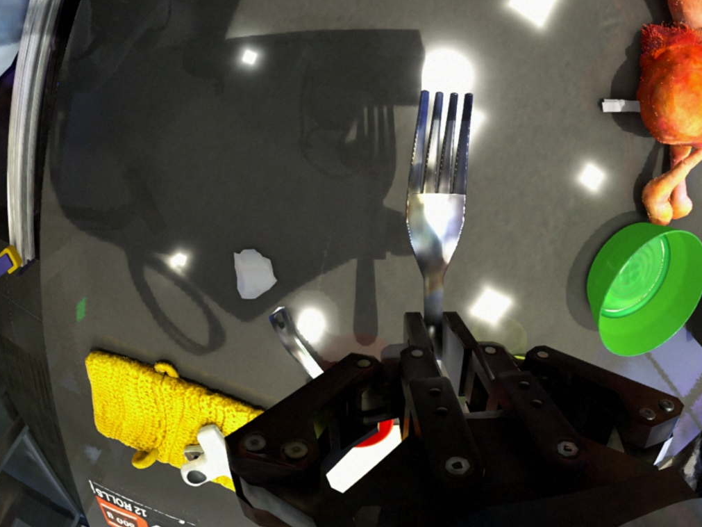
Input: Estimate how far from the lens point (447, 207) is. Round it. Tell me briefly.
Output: The distance between the lens and point (447, 207) is 16 cm.
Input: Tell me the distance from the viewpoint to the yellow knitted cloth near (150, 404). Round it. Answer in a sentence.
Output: The range from the camera to the yellow knitted cloth near (150, 404) is 35 cm.
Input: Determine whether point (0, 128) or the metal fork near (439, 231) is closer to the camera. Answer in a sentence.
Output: In this photo, of point (0, 128) and the metal fork near (439, 231), the one closer to the camera is the metal fork near (439, 231).
